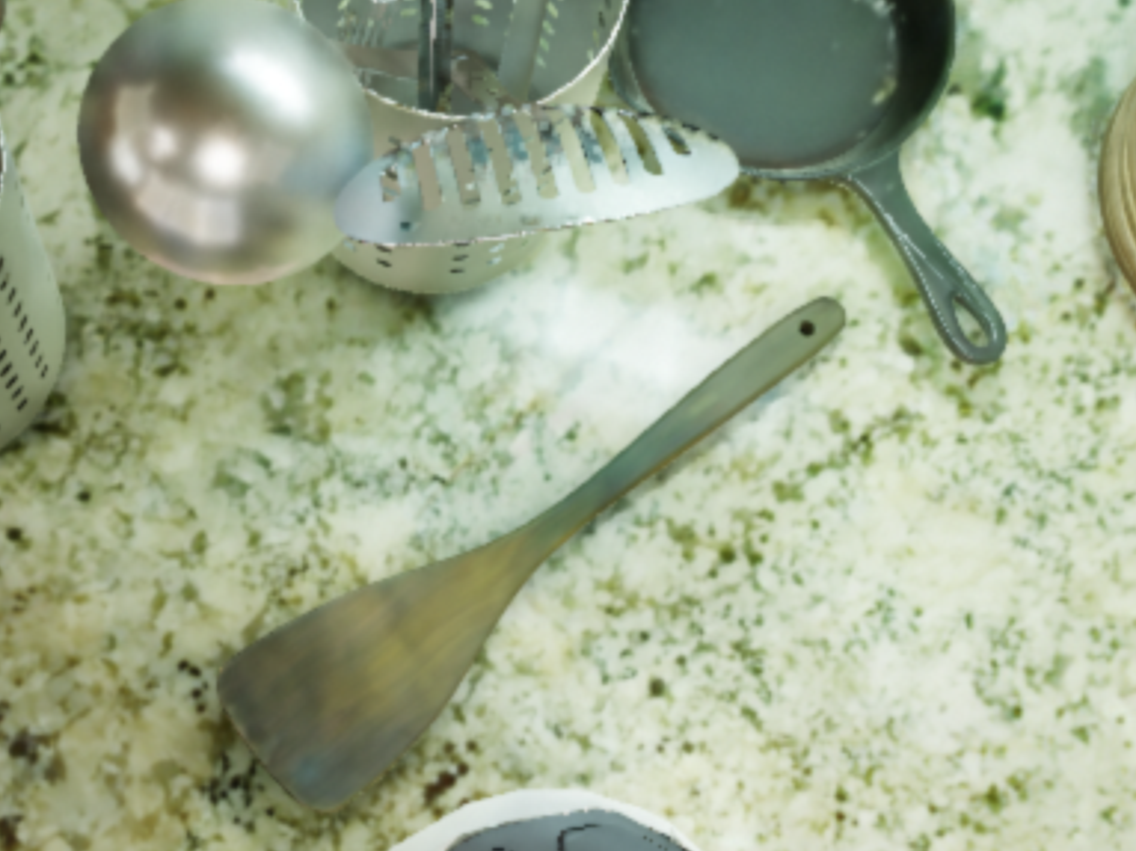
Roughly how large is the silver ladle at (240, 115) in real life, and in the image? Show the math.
Real span ≈ 8.7 cm
Opposite edges: (187, 276), (277, 6)
Span in the image = √((277 - 187)² + (276 - 6)²) = 285 px
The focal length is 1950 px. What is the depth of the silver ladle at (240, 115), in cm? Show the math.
Distance from the camera = focal length × real span / span in the image = 1950 × 8.7 / 285 = 59.5 cm
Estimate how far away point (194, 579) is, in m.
0.790
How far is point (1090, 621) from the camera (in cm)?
81.7
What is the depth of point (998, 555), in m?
0.822
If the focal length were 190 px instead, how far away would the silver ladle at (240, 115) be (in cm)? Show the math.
Distance from the camera = focal length × real span / span in the image = 190 × 8.7 / 285 = 5.8 cm
